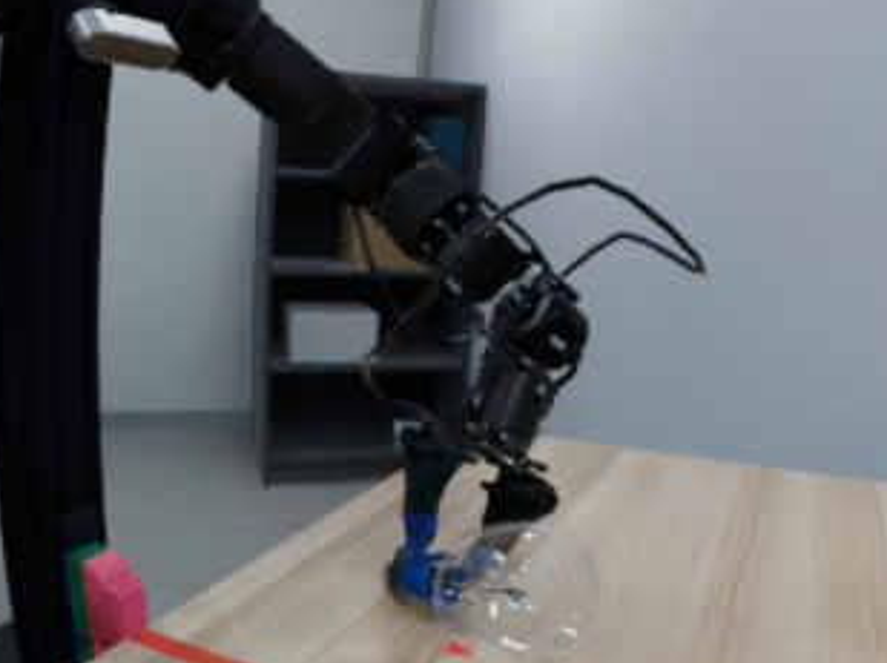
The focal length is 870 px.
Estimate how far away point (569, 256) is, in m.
2.34
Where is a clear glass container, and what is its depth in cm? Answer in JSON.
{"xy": [503, 595], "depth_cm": 51.2}
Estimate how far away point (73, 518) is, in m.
0.54
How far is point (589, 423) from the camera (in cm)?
223.1
